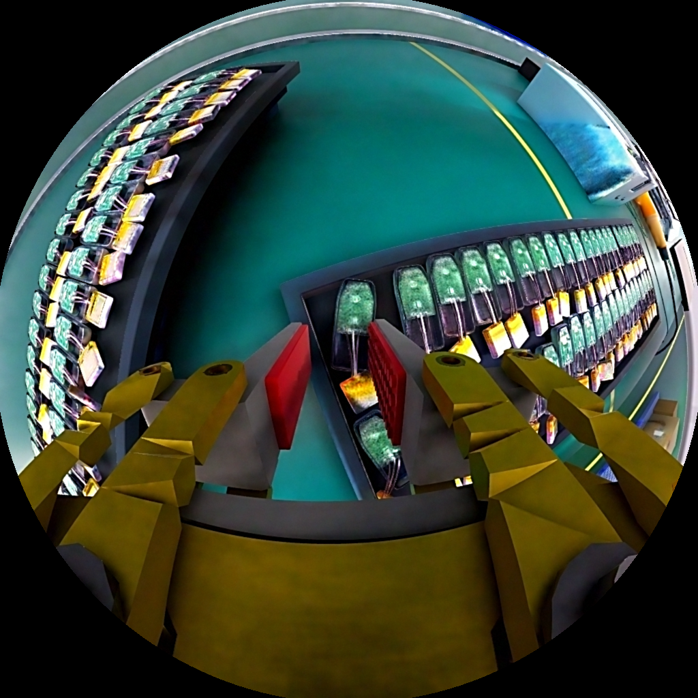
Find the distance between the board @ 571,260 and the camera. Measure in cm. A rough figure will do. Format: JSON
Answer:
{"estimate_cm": 13}
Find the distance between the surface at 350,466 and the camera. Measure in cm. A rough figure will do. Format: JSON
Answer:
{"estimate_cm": 12}
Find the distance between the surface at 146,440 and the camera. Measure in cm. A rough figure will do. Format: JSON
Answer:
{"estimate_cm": 2}
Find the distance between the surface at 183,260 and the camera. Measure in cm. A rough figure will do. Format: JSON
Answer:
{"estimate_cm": 12}
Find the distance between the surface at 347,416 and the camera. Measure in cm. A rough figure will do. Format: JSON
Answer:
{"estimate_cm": 13}
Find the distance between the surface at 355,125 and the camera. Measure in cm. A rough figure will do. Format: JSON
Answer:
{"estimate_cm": 14}
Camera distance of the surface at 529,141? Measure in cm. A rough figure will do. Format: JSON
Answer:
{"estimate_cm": 15}
